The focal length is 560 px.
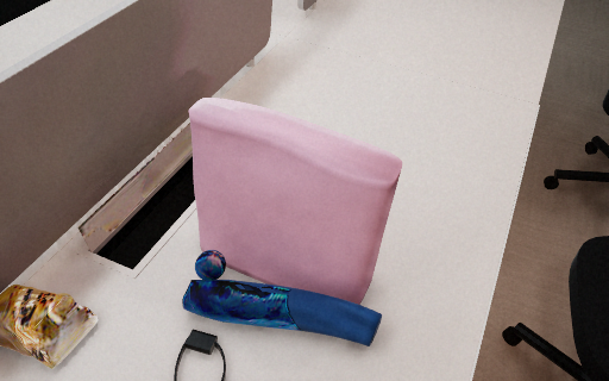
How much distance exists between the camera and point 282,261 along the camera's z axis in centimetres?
89.5

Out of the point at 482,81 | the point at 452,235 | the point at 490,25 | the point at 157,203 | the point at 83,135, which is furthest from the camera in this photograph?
the point at 490,25

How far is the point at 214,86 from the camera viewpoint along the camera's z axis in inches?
51.41

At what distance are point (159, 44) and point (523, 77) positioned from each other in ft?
3.17

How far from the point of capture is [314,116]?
131.5 cm

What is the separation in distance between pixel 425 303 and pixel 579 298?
576 millimetres

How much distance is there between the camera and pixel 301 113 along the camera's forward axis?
1319 mm

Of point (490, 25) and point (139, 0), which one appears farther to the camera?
point (490, 25)

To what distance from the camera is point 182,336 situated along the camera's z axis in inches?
33.96

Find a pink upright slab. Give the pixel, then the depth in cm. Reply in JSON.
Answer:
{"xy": [281, 223], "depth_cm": 85.6}

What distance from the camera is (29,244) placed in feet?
2.94

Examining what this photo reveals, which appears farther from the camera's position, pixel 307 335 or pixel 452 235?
pixel 452 235

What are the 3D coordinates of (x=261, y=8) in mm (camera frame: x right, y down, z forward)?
(-107, -448, 1392)

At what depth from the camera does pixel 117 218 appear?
102.0cm

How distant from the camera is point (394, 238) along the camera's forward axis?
1.04 meters

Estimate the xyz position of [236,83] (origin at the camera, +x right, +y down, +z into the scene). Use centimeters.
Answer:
(-16.9, -26.4, 139.8)

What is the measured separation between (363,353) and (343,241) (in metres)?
0.18

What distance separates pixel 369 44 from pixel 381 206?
0.93 m

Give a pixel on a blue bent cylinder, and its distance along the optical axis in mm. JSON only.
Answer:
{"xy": [330, 313], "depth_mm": 849}
